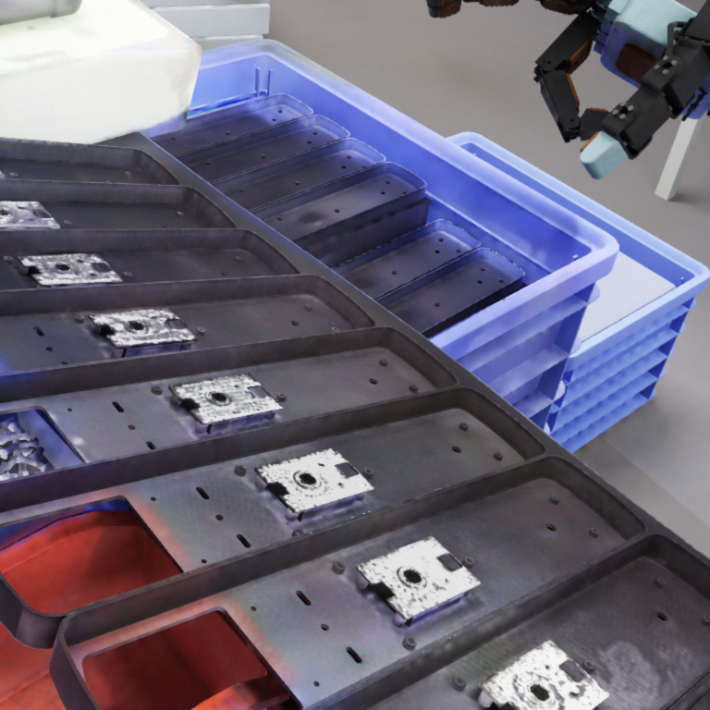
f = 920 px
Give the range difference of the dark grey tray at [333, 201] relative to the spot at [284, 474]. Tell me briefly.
Just about 69.0 centimeters.

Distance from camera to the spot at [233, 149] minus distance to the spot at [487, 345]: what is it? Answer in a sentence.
I'd say 22.4 centimeters.

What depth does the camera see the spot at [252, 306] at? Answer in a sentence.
I'd estimate 62.9 centimeters.

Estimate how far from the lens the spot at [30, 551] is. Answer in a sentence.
It's 40.4 centimeters away.

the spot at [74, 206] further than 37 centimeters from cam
yes

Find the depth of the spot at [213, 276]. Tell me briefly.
65.4 centimeters.

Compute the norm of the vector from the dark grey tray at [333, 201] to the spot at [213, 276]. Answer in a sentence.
That's roughly 51.7 centimeters.

